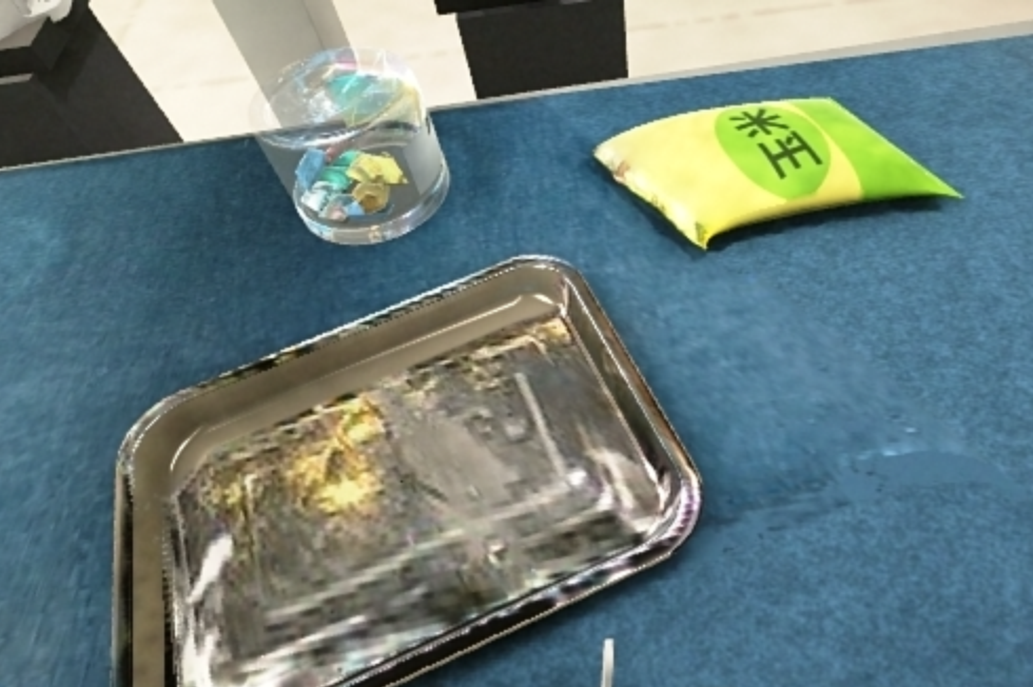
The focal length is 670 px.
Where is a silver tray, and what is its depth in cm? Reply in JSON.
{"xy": [262, 464], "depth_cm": 34.1}
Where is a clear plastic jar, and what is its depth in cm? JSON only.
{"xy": [361, 121], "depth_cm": 37.3}
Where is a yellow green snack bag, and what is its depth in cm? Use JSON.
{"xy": [814, 150], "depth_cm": 38.6}
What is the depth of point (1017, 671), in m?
0.264
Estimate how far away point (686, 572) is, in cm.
29.6
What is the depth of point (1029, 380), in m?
0.331
